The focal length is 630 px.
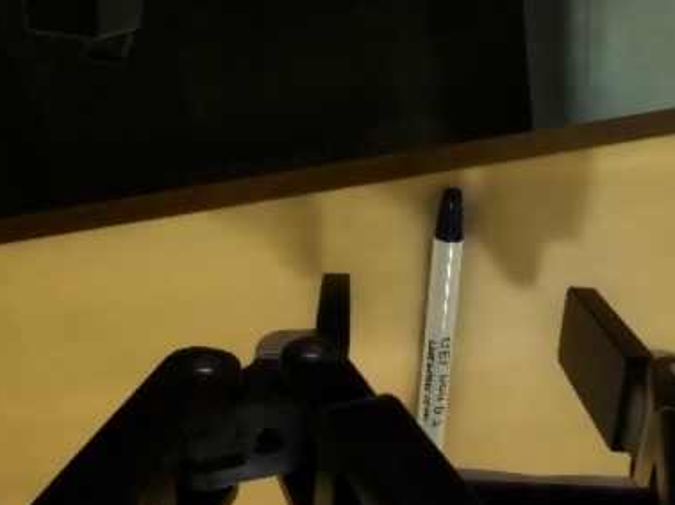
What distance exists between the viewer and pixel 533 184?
17.7 centimetres

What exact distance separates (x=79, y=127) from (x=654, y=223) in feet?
2.965

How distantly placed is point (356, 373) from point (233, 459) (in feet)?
0.090

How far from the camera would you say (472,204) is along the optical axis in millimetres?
180

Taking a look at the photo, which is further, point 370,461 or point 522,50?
point 522,50

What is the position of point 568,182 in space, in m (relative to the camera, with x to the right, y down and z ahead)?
(0.067, -0.021, 0.176)

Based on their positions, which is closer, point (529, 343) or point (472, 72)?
point (529, 343)

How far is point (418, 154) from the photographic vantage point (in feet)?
0.660

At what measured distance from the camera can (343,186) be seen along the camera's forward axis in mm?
181

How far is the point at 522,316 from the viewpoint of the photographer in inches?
7.57

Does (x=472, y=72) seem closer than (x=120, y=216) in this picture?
No

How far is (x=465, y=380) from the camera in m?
0.201

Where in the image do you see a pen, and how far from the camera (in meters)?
(443,263), 0.178 meters

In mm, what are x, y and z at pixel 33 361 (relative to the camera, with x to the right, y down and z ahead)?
(-92, 31, 202)

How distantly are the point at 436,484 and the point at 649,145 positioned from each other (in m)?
0.130

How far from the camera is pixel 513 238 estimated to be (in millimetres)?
183

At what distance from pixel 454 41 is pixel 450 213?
2.502 ft

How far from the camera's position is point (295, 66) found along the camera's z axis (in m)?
0.884
